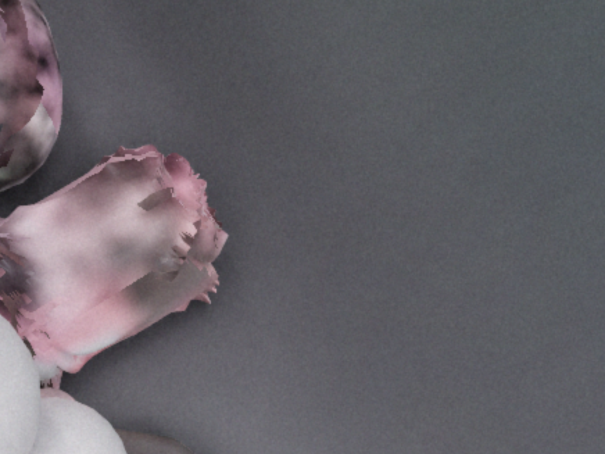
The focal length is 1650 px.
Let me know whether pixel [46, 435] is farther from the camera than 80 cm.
No.

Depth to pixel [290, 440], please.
36 cm.

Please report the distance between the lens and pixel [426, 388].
37 cm.

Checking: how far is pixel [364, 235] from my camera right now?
39 cm.

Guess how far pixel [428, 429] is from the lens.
37 cm.

